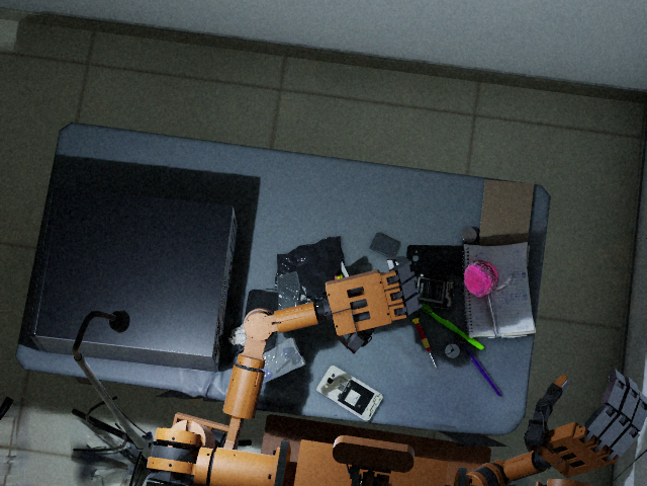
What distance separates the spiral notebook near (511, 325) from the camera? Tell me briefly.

Estimated at 4.05m.

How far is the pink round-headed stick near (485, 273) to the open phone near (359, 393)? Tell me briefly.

Roughly 0.40m.

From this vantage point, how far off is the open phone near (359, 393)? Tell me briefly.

4.03m or so.

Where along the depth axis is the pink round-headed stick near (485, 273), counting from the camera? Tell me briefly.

It's about 4.02m away.

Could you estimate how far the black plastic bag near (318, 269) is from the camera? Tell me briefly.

It's 4.07m away.

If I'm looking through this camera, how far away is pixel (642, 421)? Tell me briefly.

Depth: 3.69m.

